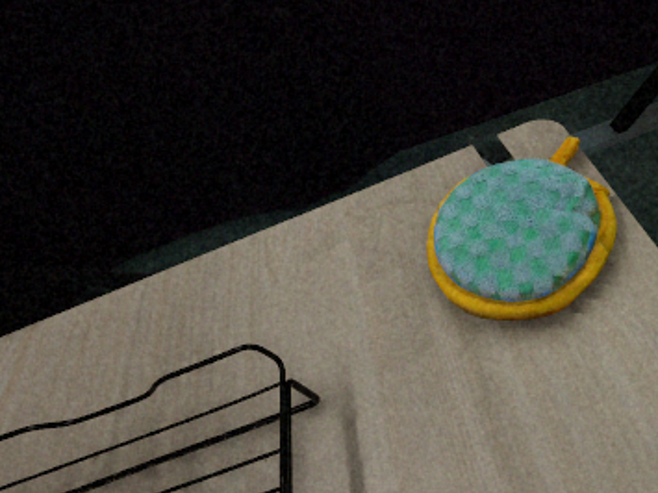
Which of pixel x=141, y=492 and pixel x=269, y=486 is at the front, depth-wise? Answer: Between pixel x=141, y=492 and pixel x=269, y=486, the one that comes first in depth is pixel x=269, y=486.
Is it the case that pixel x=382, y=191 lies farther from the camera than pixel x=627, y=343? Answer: Yes.
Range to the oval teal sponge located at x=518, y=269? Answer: The oval teal sponge located at x=518, y=269 sits 0.232 m from the camera.
